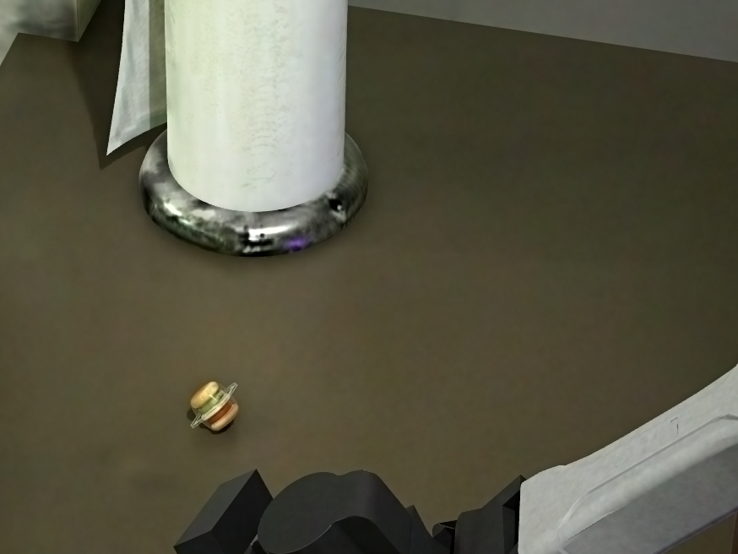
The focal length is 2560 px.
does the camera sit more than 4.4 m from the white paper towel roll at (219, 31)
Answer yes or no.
No.

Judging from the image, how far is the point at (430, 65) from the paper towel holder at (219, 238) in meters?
That's roughly 0.3 m.

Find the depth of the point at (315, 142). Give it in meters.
Its depth is about 1.9 m.

